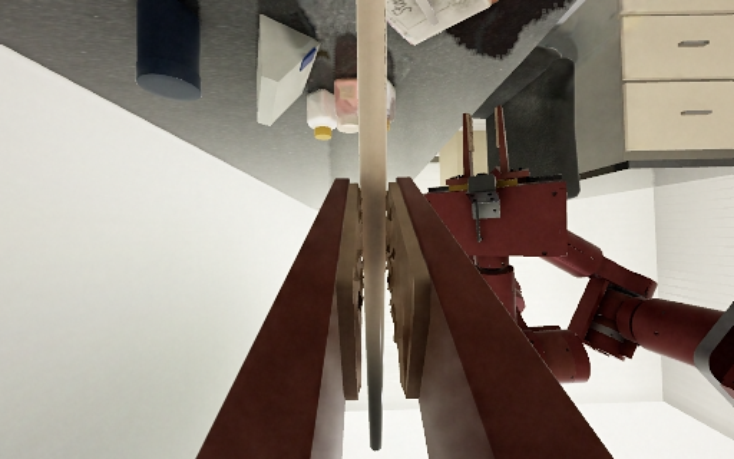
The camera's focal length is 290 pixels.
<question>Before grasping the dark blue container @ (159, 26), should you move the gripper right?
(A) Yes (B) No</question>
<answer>(B)</answer>
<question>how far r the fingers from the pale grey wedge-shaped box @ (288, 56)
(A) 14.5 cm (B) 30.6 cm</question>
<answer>(B)</answer>
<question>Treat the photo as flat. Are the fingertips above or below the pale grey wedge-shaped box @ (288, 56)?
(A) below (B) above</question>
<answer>(A)</answer>
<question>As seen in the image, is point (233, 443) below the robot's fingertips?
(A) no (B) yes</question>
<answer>(B)</answer>
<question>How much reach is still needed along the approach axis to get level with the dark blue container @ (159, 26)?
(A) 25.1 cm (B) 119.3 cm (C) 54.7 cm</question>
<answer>(A)</answer>
